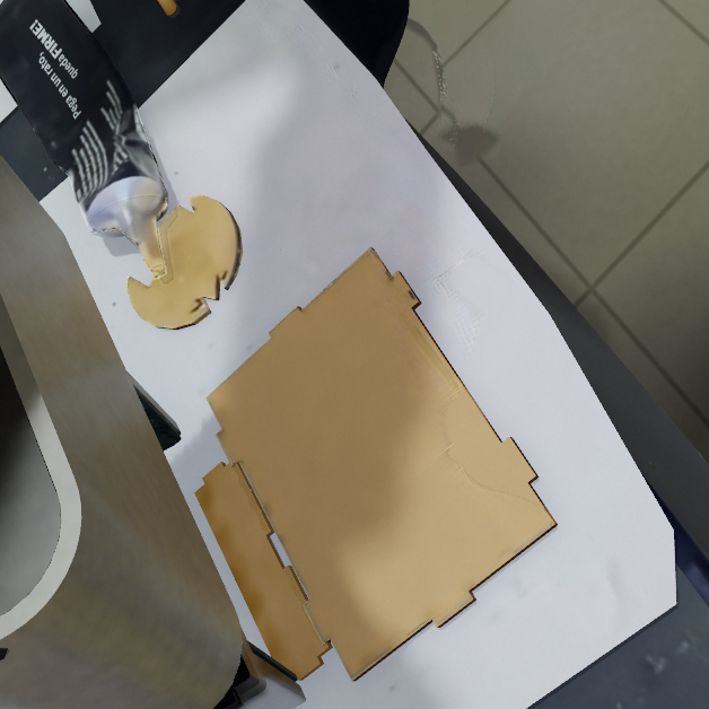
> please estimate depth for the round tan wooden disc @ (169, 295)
approximately 45.4 cm
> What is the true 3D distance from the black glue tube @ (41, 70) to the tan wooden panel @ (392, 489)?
approximately 27.1 cm
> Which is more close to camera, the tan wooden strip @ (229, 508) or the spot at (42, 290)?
the spot at (42, 290)
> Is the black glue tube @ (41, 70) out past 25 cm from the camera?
yes
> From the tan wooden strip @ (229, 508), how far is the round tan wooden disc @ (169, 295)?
approximately 9.2 cm
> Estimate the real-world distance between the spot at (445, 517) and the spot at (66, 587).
approximately 19.6 cm
